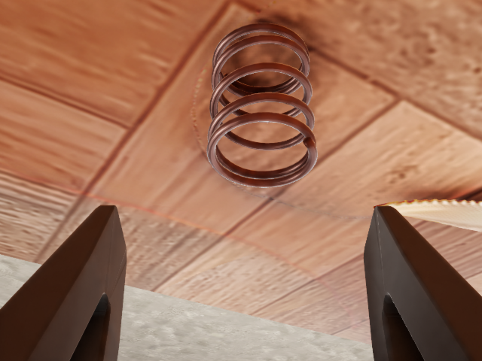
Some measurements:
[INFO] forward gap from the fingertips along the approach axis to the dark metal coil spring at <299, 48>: 3.6 cm
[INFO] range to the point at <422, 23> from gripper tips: 5.9 cm
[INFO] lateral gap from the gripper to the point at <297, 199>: Right: 1.7 cm
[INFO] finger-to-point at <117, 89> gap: 5.5 cm
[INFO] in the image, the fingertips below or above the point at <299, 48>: Below
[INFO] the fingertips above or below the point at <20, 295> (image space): Above
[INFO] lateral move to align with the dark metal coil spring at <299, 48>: Right: 1.1 cm
